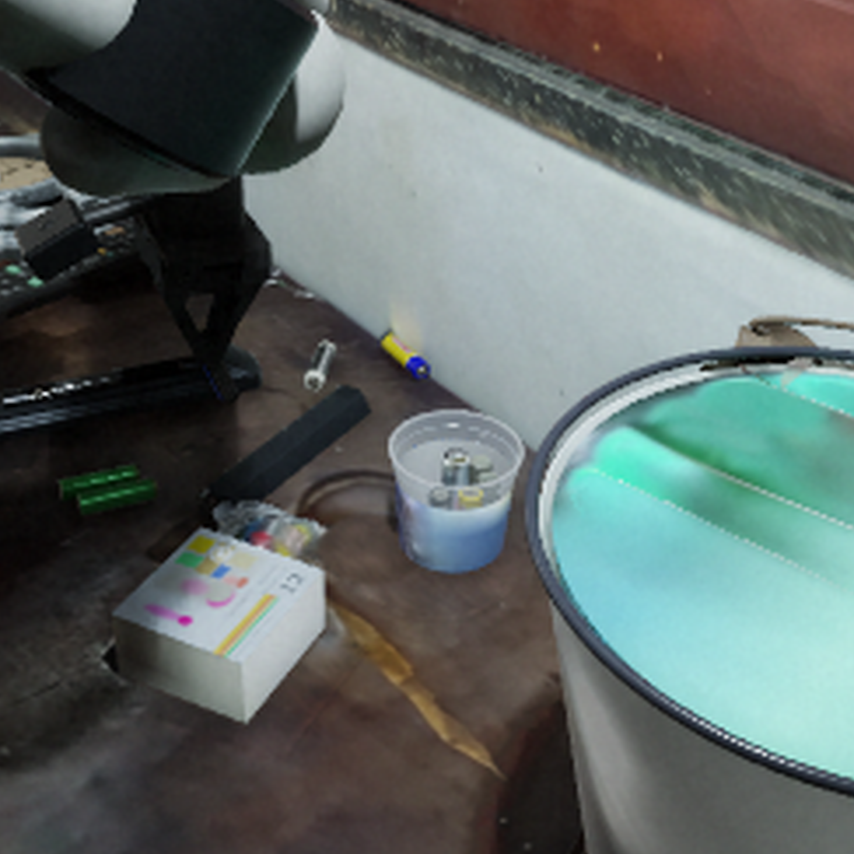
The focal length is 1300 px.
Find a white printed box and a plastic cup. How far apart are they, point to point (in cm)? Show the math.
White printed box: pixel (222, 614), depth ≈ 69.4 cm
Plastic cup: pixel (470, 519), depth ≈ 77.5 cm
Gap across the image ≈ 13.7 cm
Depth gap = 77.5 - 69.4 = 8.1 cm
Distance = √(gap across the image² + depth gap²) = √(13.7² + 8.1²) = 15.9 cm
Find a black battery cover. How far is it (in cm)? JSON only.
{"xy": [281, 456], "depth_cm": 87.0}
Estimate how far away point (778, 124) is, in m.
0.668
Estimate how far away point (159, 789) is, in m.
0.649
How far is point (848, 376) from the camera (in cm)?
57.3
